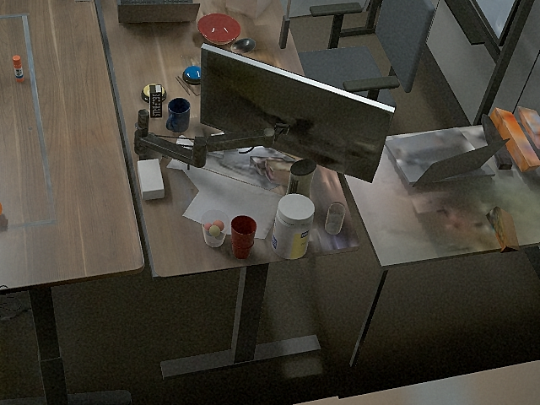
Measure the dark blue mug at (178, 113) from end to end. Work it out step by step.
Real span ≈ 12.6 cm
Edges: (177, 133), (179, 97)
Span in the image = √((179 - 177)² + (133 - 97)²) = 36 px
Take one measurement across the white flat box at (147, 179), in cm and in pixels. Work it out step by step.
Real span ≈ 7.6 cm
Edges: (139, 181), (161, 177)
Span in the image = √((161 - 139)² + (181 - 177)²) = 22 px
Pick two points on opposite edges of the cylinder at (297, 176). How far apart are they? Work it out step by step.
Real span ≈ 7.6 cm
Edges: (290, 175), (312, 179)
Span in the image = √((312 - 290)² + (179 - 175)²) = 22 px
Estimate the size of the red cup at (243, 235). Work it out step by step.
Real span ≈ 14.4 cm
Edges: (242, 258), (244, 215)
Span in the image = √((244 - 242)² + (258 - 215)²) = 43 px
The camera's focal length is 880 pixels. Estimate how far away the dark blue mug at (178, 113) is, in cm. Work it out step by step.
Depth = focal length · real span / span in the image = 880 · 12.6 / 36 = 308.0 cm
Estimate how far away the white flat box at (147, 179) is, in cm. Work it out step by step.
Depth = focal length · real span / span in the image = 880 · 7.6 / 22 = 304.0 cm
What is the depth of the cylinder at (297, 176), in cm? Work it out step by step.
Depth = focal length · real span / span in the image = 880 · 7.6 / 22 = 304.0 cm
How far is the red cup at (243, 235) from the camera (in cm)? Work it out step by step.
Depth = focal length · real span / span in the image = 880 · 14.4 / 43 = 294.7 cm
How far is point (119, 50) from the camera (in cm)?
338.8
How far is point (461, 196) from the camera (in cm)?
323.8
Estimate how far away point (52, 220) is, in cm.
276.4
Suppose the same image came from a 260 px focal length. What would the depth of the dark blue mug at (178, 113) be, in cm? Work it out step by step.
Depth = focal length · real span / span in the image = 260 · 12.6 / 36 = 91.0 cm
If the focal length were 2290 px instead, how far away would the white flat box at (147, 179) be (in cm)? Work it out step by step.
Depth = focal length · real span / span in the image = 2290 · 7.6 / 22 = 791.1 cm
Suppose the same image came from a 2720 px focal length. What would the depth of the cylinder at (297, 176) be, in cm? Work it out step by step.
Depth = focal length · real span / span in the image = 2720 · 7.6 / 22 = 939.6 cm
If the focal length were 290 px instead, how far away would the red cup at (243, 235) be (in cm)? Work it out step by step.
Depth = focal length · real span / span in the image = 290 · 14.4 / 43 = 97.1 cm
